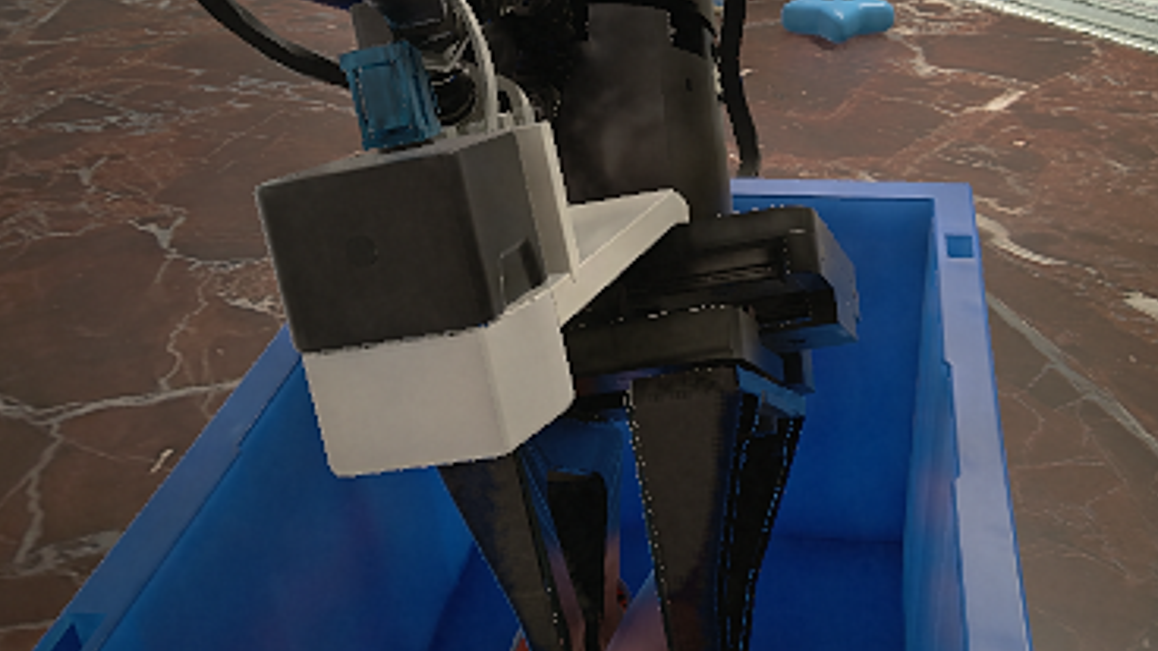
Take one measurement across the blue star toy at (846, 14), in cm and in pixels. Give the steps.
Physical size: about 6.5 cm
Opposite edges: (780, 14), (892, 14)
Apparent size = 892 - 780 = 112 px
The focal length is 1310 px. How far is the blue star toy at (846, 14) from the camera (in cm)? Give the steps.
Depth = focal length * physical size / apparent size = 1310 * 6.5 / 112 = 76.0 cm
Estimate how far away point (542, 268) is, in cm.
20.6
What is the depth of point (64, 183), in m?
0.607
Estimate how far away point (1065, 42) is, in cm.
74.9
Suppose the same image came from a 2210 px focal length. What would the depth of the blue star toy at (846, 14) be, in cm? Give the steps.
Depth = focal length * physical size / apparent size = 2210 * 6.5 / 112 = 128.3 cm
